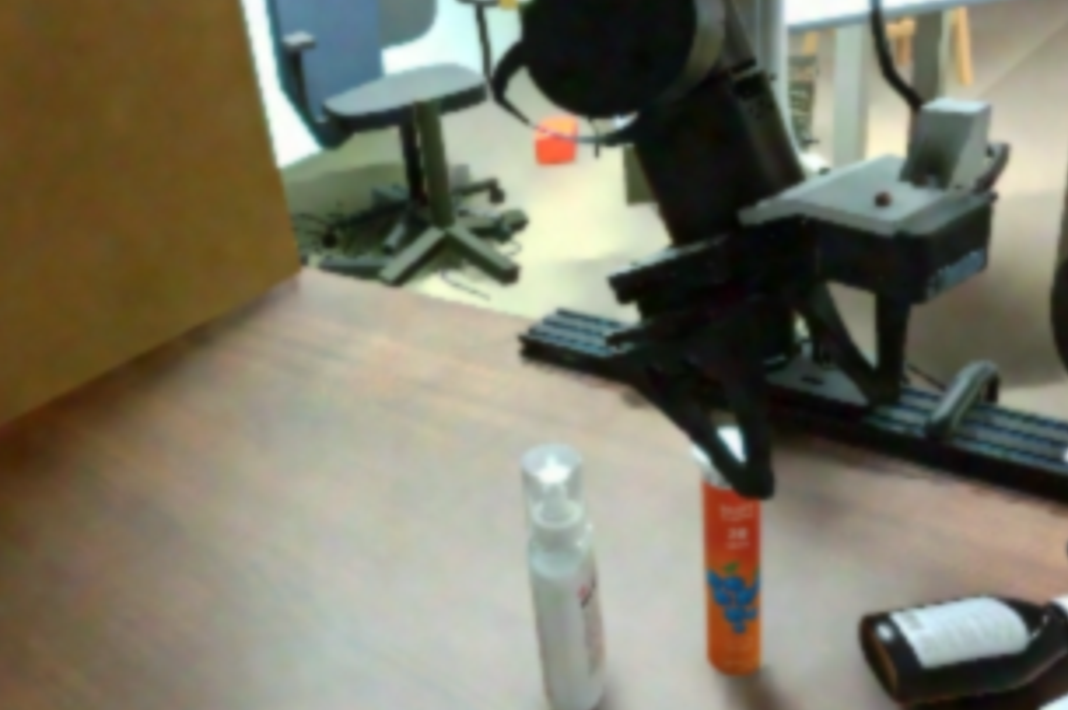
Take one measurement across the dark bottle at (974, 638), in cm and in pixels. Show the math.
Real span: about 4.8 cm
Edge pixels: (968, 595), (983, 692)
Span in the image = sqrt((983 - 968)^2 + (692 - 595)^2) = 98 px
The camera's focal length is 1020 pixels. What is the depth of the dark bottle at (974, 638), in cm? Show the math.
Distance from the camera = focal length * real span / span in the image = 1020 * 4.8 / 98 = 50.0 cm
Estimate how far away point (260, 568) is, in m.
0.695
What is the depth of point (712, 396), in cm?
77.2
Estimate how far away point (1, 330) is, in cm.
93.6
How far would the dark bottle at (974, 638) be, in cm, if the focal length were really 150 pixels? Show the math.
Distance from the camera = focal length * real span / span in the image = 150 * 4.8 / 98 = 7.3 cm
